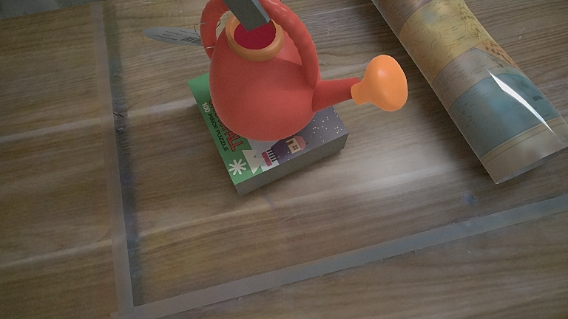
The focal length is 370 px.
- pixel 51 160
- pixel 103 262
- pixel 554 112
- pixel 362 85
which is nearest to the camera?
pixel 362 85

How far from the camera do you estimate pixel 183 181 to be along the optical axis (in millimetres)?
479

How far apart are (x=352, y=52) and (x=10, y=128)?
19.44 inches

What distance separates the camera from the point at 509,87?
408 mm

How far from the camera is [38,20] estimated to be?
1.909ft

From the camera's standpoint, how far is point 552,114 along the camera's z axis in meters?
0.400

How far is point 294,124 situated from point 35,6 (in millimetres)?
756

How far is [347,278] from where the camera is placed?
43.2 centimetres

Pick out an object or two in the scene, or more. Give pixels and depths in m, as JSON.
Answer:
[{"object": "red watering can", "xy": [286, 88], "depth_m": 0.353}, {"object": "multicoloured roll", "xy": [477, 105], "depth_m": 0.421}]

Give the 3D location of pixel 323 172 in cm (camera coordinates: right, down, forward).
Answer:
(5.1, 1.7, 48.1)

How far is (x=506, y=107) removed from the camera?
0.403 metres

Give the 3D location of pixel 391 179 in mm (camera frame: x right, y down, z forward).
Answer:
(138, 26, 475)

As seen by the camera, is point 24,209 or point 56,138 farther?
point 56,138

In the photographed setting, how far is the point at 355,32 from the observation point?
56.2cm

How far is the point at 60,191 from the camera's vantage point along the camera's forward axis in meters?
0.477

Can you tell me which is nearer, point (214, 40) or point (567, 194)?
point (214, 40)

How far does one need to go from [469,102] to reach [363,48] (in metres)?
0.185

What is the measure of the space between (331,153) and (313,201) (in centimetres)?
6.9
